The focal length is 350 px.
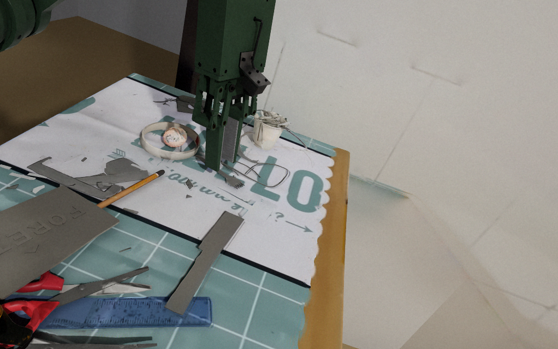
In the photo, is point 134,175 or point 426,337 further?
point 426,337

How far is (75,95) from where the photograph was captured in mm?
2075

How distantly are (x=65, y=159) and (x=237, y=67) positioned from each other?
0.820 feet

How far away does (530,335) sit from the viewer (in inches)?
44.22

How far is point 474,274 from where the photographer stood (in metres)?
1.03

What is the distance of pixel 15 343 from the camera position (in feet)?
0.85

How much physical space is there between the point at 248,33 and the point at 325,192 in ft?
0.91

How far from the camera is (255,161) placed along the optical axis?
0.58 metres

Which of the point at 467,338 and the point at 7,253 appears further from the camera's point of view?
the point at 467,338

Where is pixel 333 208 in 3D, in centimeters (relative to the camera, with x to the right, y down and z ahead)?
(8.5, 5.2, 54.7)

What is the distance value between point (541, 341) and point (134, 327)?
1.33 metres

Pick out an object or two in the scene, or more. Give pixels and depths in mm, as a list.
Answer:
- orange pencil [105, 203]: 406 mm
- red-handled scissors [40, 308]: 291 mm
- long grey strip [227, 226]: 443 mm
- blue ruler [143, 312]: 324 mm
- grey embossed sheet [31, 222]: 355 mm

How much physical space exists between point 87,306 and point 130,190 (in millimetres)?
157

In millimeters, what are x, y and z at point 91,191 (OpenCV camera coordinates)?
(-224, 20, 420)

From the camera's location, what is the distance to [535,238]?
93.1 centimetres

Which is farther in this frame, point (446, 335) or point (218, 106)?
point (446, 335)

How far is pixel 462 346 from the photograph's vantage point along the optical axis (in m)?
1.21

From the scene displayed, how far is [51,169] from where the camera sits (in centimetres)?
43.1
